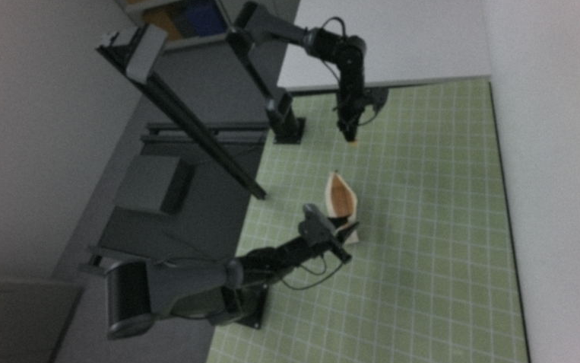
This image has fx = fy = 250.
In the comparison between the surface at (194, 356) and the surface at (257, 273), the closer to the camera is the surface at (257, 273).
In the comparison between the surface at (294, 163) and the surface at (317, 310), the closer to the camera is the surface at (317, 310).
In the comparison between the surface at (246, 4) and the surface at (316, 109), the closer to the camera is the surface at (246, 4).
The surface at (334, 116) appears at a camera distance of 0.93 m.
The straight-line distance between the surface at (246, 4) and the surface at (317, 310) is 0.78 m.
